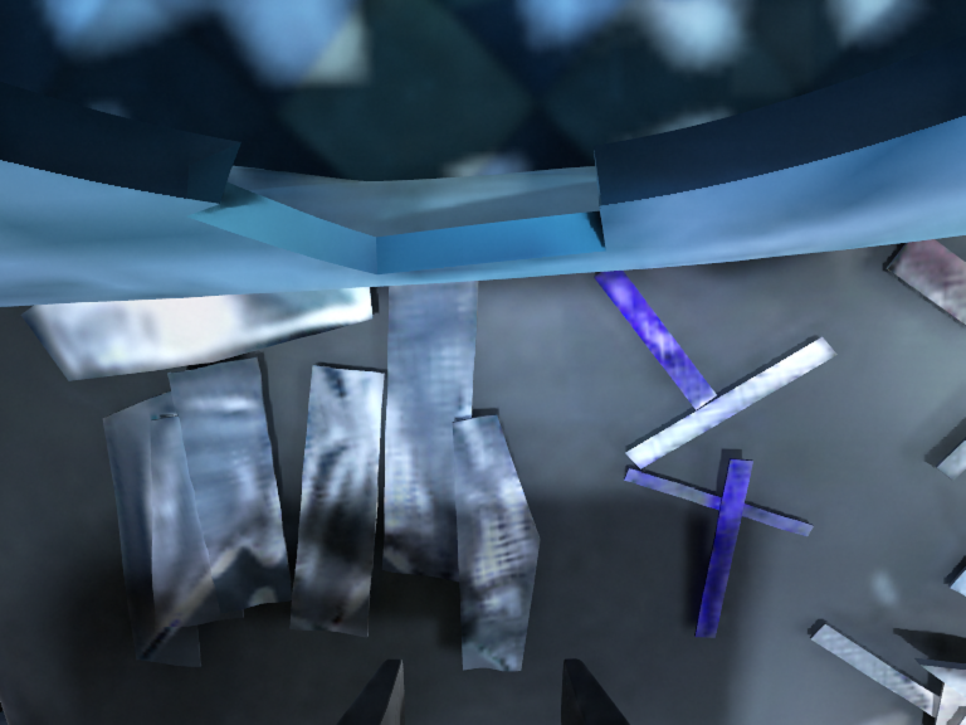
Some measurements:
Prompt: how much further forward from the fingertips to the silver strip at x=503, y=575
[mm]
Response: 15 mm

Prompt: As viewed from the wrist camera, by how much is the silver strip at x=503, y=575 above or below the gripper's line? [mm]
Response: 12 mm up

Prompt: Compute the depth of the purple scrap at x=653, y=330 in camera coordinates.
(a) 107 mm
(b) 204 mm
(c) 387 mm
(d) 733 mm
Response: a

Prompt: What's the remaining forward stroke to the point at x=526, y=410? [mm]
Response: 19 mm

Prompt: What is the full left/right, up/down, forward/back move of the jaws toward the point at x=429, y=9?
(a) 8 mm left, 113 mm up and 18 mm forward
(b) 8 mm left, 113 mm down and 18 mm forward
Response: a

Prompt: How far is the point at x=798, y=310 from the end of the gripper fingers?
(a) 144 mm
(b) 89 mm
Response: b

Prompt: Sideways adjustment for the silver strip at x=503, y=575? [mm]
Response: 4 mm right

